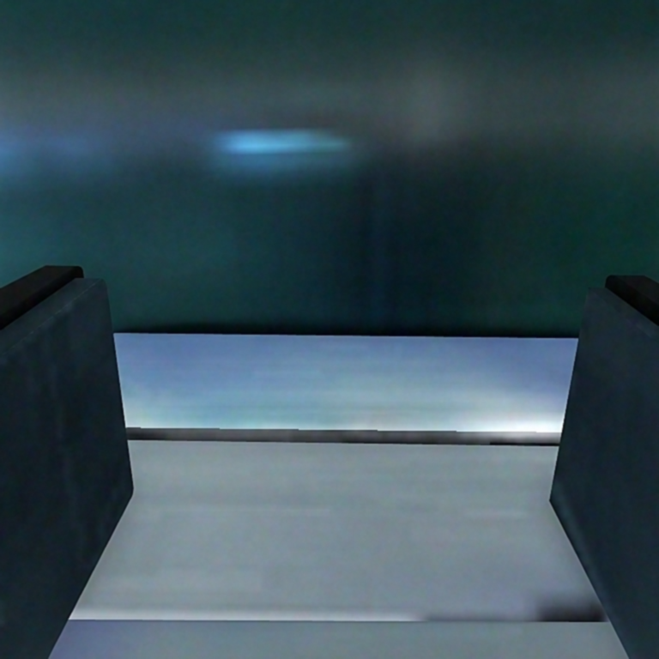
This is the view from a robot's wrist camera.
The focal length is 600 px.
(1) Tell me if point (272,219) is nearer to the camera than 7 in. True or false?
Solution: True
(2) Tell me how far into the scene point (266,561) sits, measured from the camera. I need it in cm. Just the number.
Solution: 6.7
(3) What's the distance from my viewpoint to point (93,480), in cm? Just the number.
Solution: 6.3
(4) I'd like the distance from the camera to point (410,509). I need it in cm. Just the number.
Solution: 7.5
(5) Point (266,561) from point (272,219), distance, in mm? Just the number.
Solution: 60
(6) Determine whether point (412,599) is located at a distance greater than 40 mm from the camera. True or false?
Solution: True
